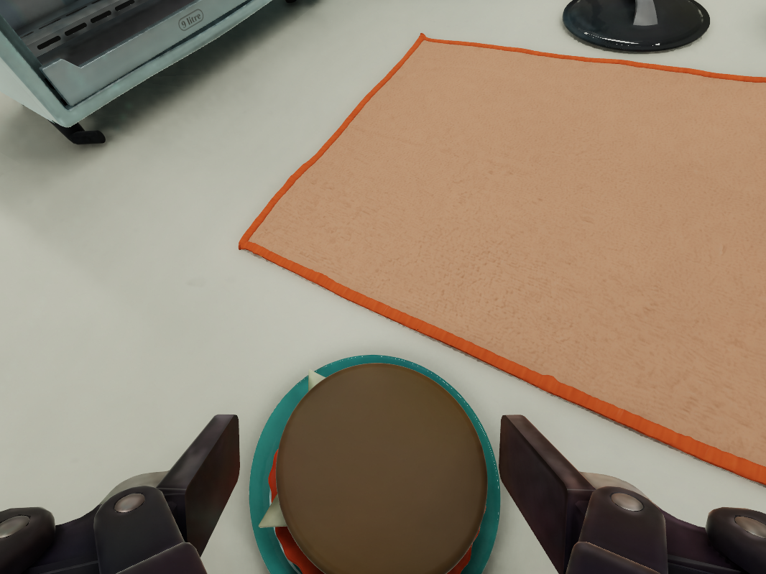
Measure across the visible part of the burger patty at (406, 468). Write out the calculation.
Actual size ≈ 6.6 cm
Edge pixels: (276, 468), (486, 468)
Size in the image = 486 - 276 = 210 px
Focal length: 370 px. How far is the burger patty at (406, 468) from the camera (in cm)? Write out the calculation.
Depth = focal length * actual size / size in the image = 370 * 6.6 / 210 = 11.6 cm
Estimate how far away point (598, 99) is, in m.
0.271
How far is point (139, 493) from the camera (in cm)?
7.5
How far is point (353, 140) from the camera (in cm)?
28.0
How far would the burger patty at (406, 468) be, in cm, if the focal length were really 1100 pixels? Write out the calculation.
Depth = focal length * actual size / size in the image = 1100 * 6.6 / 210 = 34.6 cm
